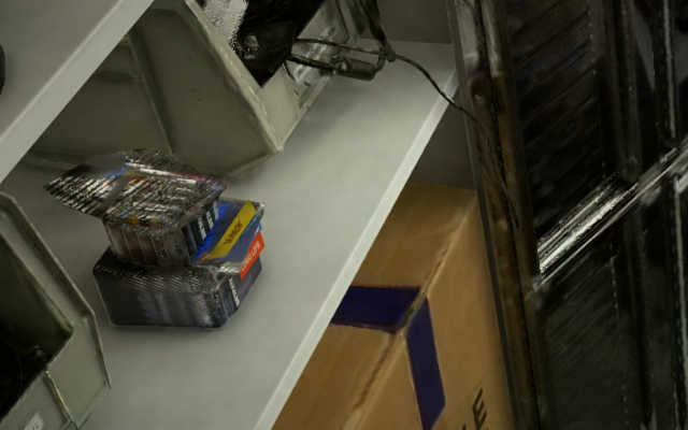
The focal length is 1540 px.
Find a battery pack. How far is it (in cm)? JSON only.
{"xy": [205, 254], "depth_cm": 103.8}
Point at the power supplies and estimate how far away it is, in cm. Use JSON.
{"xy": [338, 66], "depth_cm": 114.1}
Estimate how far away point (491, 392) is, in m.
1.41
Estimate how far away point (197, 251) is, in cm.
104.2
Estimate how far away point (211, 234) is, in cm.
105.3
